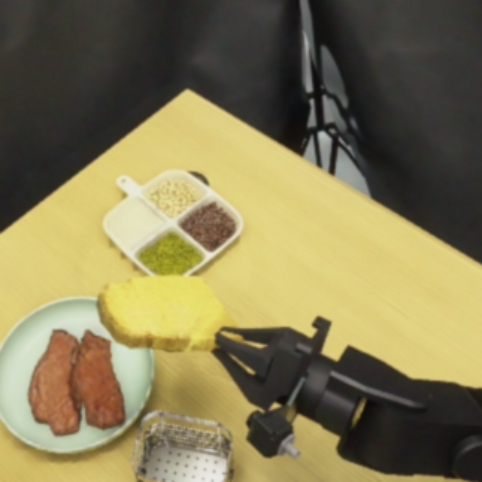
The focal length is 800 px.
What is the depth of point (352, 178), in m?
2.09
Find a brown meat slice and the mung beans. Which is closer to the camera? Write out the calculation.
Brown meat slice: pixel (54, 385), depth ≈ 100.2 cm
Mung beans: pixel (170, 248), depth ≈ 110.8 cm
Compare the depths: 100.2 < 110.8
Answer: brown meat slice
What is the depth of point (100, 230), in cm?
116.7
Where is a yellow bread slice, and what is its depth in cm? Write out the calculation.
Location: (184, 309)
Edge pixels: (98, 314), (228, 314)
Size in pixels = 228 - 98 = 130 px
Actual size ≈ 12.8 cm
Depth = focal length * actual size / size in pixels = 800 * 12.8 / 130 = 78.8 cm
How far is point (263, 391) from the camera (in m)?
0.69
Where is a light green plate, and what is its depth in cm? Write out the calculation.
Location: (82, 318)
Edge pixels: (12, 328), (125, 429)
Size in pixels = sqrt((125 - 12)^2 + (429 - 328)^2) = 152 px
Actual size ≈ 20.1 cm
Depth = focal length * actual size / size in pixels = 800 * 20.1 / 152 = 105.8 cm
